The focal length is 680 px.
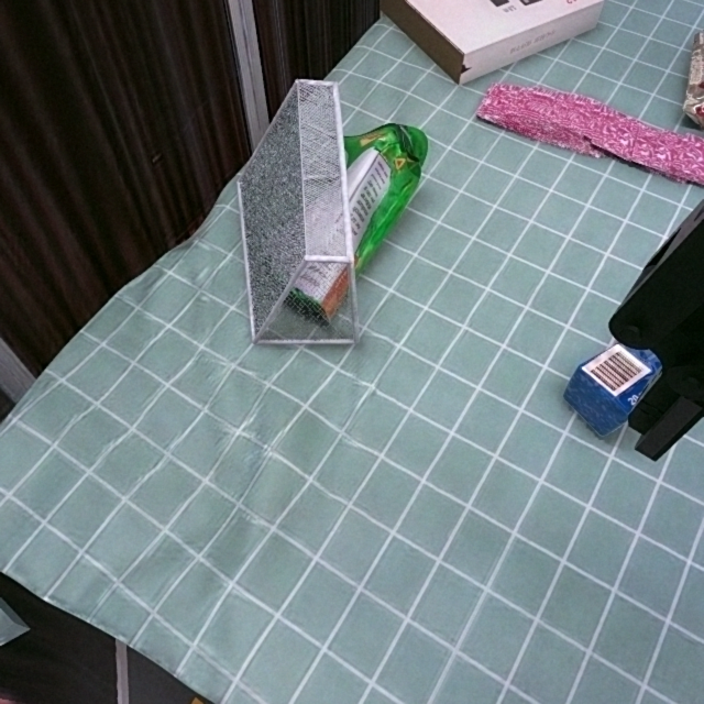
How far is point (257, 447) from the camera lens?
53.0cm

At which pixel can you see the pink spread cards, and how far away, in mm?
(486,110), 729 mm

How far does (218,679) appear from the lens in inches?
17.61

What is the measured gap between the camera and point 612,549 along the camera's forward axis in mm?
495

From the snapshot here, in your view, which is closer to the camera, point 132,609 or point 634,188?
point 132,609

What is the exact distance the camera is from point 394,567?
489 millimetres

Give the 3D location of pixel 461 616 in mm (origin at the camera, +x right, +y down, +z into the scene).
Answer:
(76, 184, 472)

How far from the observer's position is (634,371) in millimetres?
511

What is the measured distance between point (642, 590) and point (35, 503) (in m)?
0.450

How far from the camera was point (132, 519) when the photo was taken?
1.656ft

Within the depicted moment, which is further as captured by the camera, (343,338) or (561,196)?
(561,196)

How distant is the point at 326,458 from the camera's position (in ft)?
1.751

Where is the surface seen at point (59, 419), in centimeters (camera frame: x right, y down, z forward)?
(-23.4, 5.4, 54.3)

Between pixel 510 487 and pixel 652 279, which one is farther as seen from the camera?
pixel 510 487

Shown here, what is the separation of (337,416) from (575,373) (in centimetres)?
19.0

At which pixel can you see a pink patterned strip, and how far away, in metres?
(609, 129), 0.707 metres

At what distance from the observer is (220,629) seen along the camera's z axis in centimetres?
45.9

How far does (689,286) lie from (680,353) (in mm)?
28

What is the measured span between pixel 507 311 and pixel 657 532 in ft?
0.710
